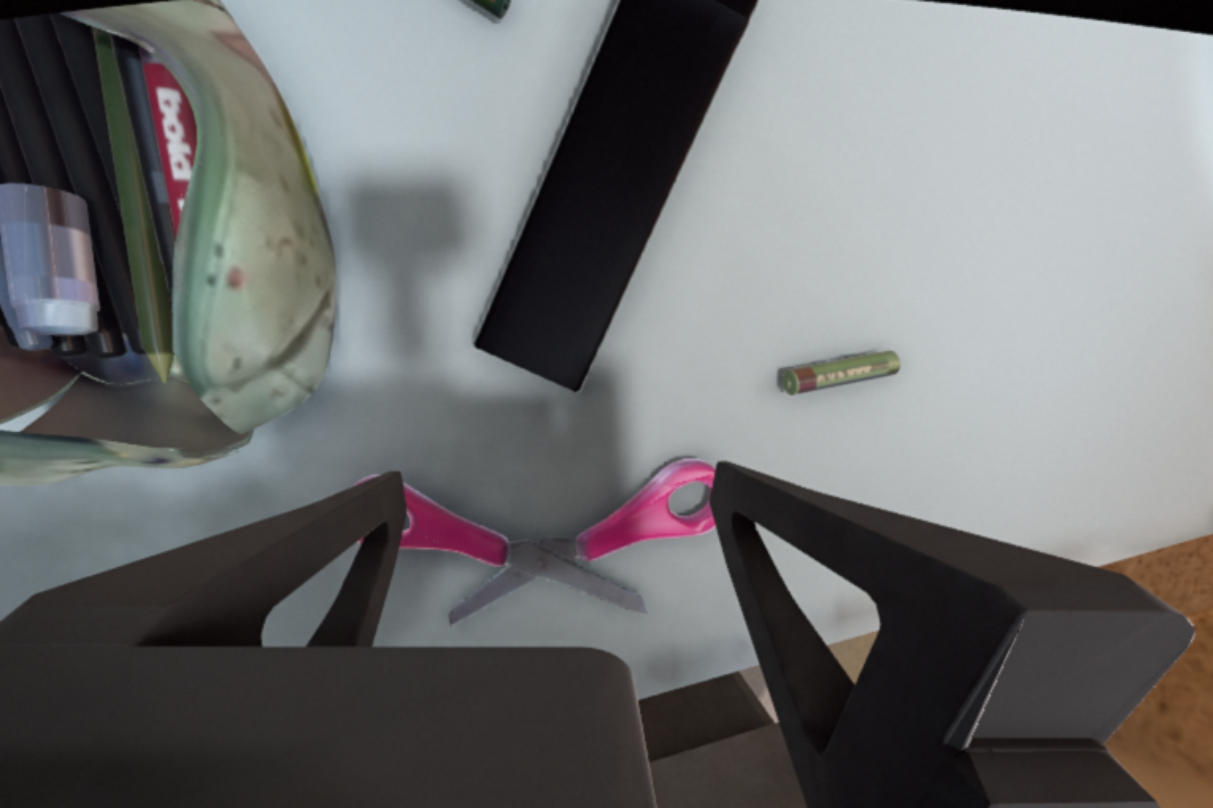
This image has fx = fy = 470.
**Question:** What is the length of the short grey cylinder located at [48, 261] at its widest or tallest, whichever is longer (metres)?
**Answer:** It comes to about 0.044 m.

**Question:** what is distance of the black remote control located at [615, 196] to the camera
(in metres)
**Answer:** 0.168 m.

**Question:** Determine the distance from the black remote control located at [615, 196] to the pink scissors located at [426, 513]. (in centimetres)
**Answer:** Roughly 13.7 cm in a straight line.

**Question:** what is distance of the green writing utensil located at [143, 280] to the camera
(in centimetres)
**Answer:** About 14.8 cm.

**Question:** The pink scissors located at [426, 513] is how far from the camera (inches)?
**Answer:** It's 7.2 in away.

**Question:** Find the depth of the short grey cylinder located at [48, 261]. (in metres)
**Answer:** 0.142 m or so.

